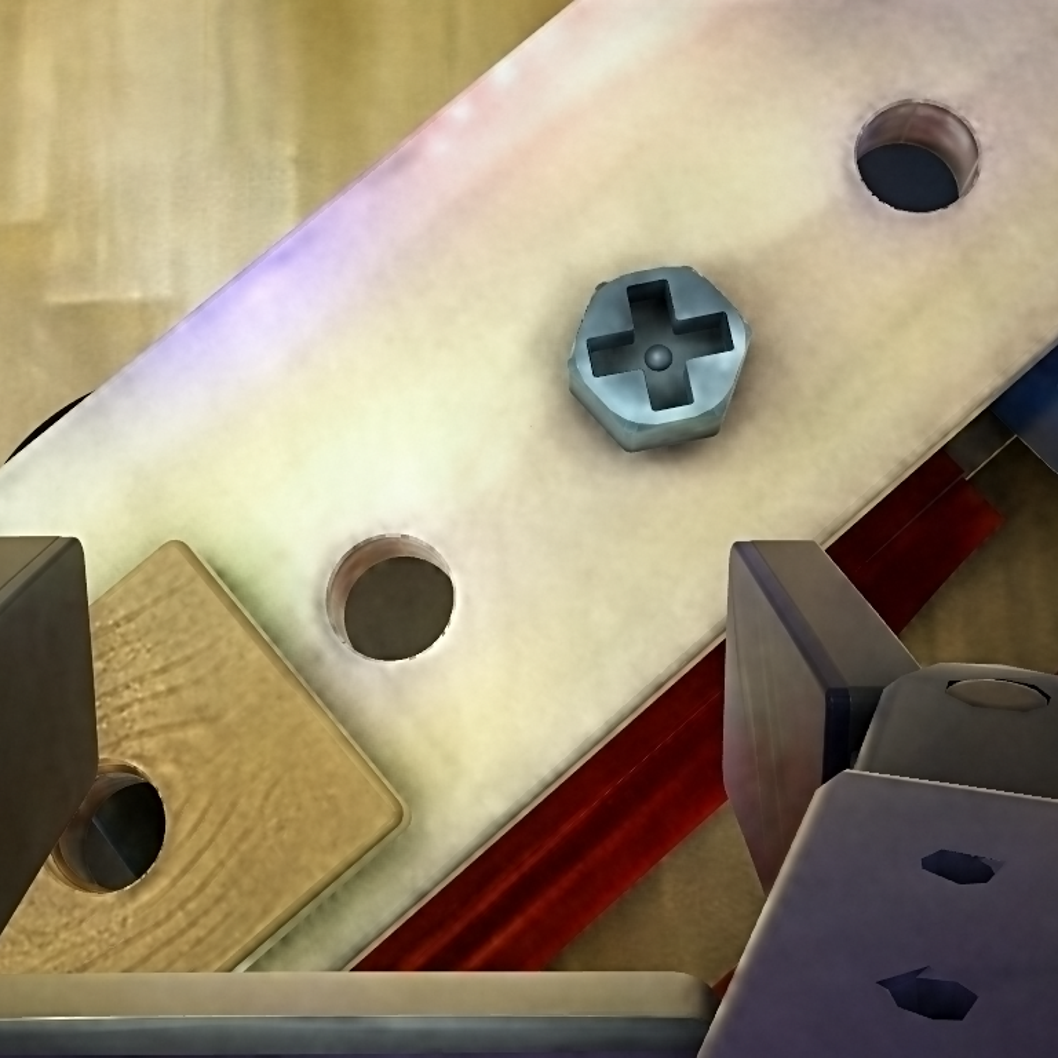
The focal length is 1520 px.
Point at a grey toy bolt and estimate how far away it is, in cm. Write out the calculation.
Position in the image: (644, 386)
Opposite edges: (624, 450), (689, 266)
Span in pixels = √((689 - 624)² + (450 - 266)²) = 195 px
Physical span ≈ 2.1 cm
Distance from the camera = focal length × physical span / span in pixels = 1520 × 2.1 / 195 = 16.4 cm
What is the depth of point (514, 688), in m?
0.167
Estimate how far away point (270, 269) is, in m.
0.181
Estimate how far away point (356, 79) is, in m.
0.321
